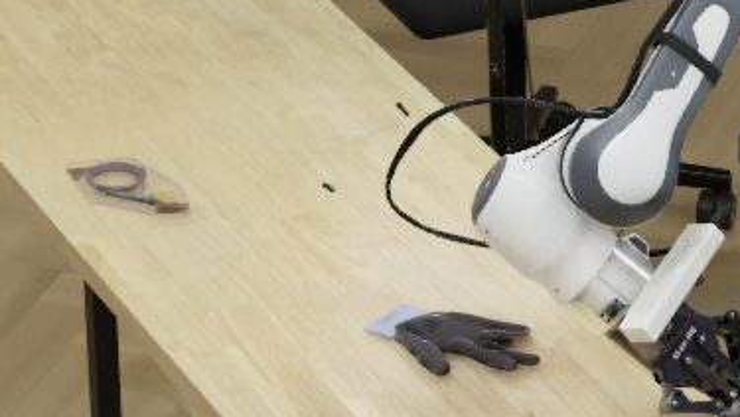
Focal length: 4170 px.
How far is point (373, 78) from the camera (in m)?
4.922
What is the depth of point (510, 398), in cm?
429.0
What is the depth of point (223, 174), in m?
4.701
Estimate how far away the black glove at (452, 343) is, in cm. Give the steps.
Real size ≈ 18.7 cm
Edges: (369, 332), (538, 355)
Apparent size = √((538 - 369)² + (355 - 332)²) = 171 px
Depth = focal length · real size / apparent size = 4170 · 18.7 / 171 = 456.0 cm
